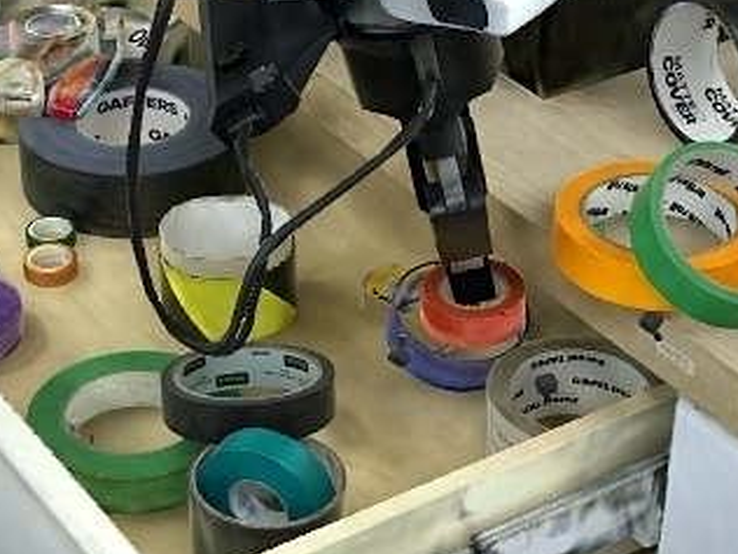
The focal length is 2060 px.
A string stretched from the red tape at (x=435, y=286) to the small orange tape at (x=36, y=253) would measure thirty-five centimetres.
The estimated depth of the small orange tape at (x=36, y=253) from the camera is one hundred thirty centimetres.
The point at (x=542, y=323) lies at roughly one hundred twenty-seven centimetres from the camera.
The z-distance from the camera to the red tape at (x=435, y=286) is one hundred five centimetres.
